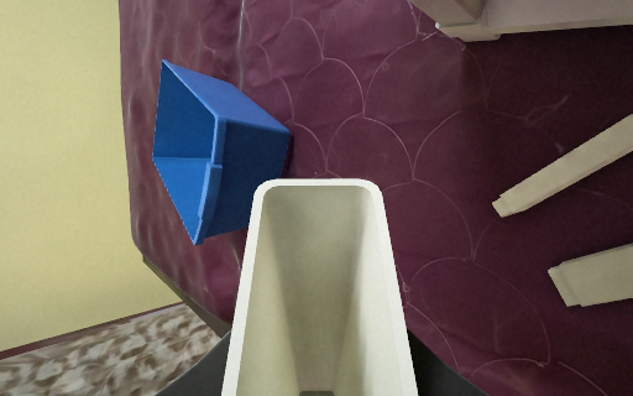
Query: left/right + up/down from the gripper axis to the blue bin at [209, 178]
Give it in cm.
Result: 15.9 cm left, 10.1 cm down.
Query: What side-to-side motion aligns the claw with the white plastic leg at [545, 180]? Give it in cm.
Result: 19.6 cm right.
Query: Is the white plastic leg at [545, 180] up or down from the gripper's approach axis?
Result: Down.
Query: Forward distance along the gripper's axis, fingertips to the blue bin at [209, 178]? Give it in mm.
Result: Around 399 mm.
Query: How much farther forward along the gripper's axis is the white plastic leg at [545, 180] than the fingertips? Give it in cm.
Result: Around 20.4 cm.
